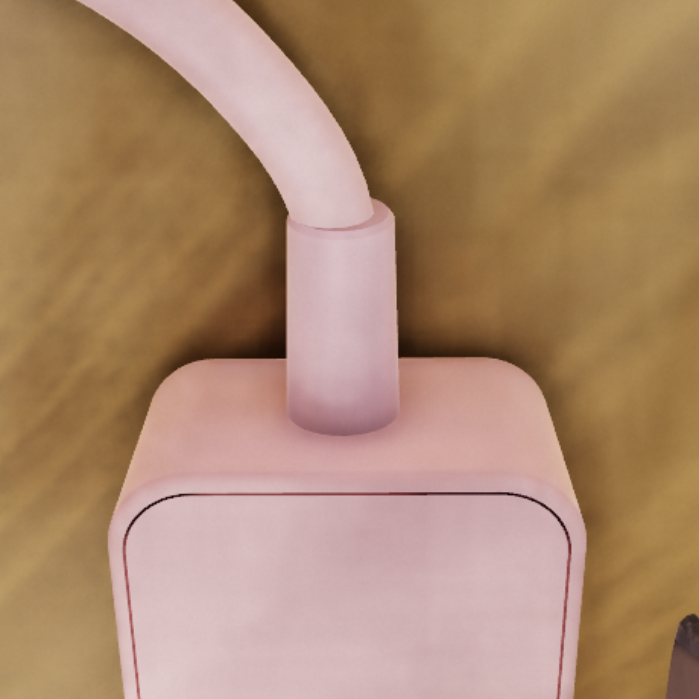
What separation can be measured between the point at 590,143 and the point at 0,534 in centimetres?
7.9

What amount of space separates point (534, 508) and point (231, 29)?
50mm

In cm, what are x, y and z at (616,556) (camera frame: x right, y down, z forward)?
(3.0, 2.4, 17.3)

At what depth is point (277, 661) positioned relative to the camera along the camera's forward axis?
5.72 inches

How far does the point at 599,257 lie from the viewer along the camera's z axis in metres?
0.156

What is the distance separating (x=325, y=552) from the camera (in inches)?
5.48

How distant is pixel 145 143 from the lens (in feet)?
0.493

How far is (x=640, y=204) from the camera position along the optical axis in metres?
0.153

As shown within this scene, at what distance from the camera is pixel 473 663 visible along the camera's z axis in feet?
0.476

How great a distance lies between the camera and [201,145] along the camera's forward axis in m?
0.150

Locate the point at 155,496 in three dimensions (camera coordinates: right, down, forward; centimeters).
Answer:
(-1.8, 1.3, 13.7)

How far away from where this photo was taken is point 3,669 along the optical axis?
18.1cm

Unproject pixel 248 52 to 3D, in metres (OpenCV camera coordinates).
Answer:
(-0.008, -0.025, 0.128)

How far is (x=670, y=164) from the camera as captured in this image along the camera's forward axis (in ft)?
0.496
